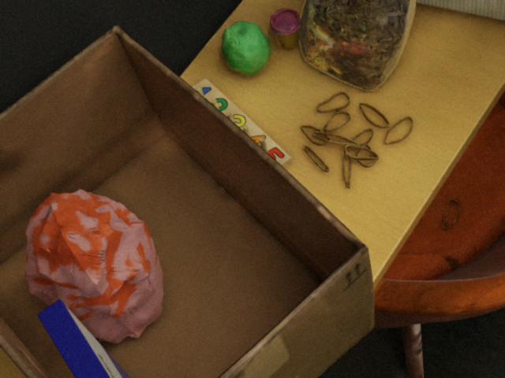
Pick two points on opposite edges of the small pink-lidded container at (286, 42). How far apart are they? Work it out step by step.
True size ≈ 3.5 cm
Opposite edges: (277, 42), (298, 37)
Size in the image = √((298 - 277)² + (42 - 37)²) = 22 px
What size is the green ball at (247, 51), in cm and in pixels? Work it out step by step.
True size ≈ 8.4 cm
Opposite edges: (228, 26), (262, 69)
Size in the image = √((262 - 228)² + (69 - 26)²) = 55 px
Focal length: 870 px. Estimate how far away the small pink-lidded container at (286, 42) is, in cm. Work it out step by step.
Distance = focal length × true size / size in the image = 870 × 3.5 / 22 = 138.4 cm
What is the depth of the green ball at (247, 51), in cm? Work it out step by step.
Distance = focal length × true size / size in the image = 870 × 8.4 / 55 = 132.9 cm
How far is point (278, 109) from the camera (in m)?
1.353
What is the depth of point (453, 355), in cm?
187.5
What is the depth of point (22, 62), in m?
1.147
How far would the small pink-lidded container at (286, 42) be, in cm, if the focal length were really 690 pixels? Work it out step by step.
Distance = focal length × true size / size in the image = 690 × 3.5 / 22 = 109.8 cm
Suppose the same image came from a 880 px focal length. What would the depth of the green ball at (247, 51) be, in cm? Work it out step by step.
Distance = focal length × true size / size in the image = 880 × 8.4 / 55 = 134.4 cm
